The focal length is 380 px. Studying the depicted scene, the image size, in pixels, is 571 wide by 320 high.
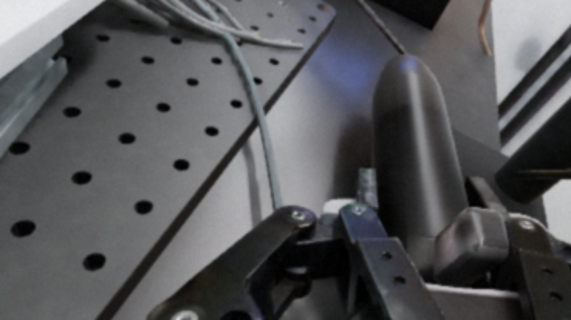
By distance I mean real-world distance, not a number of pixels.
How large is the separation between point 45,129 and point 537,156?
0.241 m

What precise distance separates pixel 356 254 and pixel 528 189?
17.2 cm

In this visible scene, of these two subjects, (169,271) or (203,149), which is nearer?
(169,271)

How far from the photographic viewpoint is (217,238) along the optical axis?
16.7 centimetres

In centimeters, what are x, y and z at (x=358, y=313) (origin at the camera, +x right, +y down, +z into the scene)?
(1.7, 3.4, 8.3)

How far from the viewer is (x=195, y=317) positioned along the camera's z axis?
79mm

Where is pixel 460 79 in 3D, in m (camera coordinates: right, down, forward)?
(0.161, -0.074, 0.329)

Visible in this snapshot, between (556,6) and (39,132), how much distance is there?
95.3 cm

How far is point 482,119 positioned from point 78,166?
0.277m

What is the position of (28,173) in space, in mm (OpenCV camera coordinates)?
(-91, 5, 151)

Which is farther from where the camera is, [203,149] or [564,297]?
[203,149]

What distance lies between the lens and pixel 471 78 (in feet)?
1.107

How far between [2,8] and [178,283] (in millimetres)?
107

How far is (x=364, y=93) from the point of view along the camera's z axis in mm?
270

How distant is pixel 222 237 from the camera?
16.8cm

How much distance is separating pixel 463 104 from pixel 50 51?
27.7cm

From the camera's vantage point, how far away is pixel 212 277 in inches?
3.57

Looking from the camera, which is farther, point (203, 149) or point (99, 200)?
point (203, 149)

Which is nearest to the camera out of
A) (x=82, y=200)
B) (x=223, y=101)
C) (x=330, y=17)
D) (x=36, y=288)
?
(x=36, y=288)

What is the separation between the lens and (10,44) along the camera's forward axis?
0.125m

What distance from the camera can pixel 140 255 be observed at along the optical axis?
0.140 metres

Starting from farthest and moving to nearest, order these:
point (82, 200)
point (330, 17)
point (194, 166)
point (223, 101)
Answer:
1. point (330, 17)
2. point (223, 101)
3. point (194, 166)
4. point (82, 200)

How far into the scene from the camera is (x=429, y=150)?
0.148 m
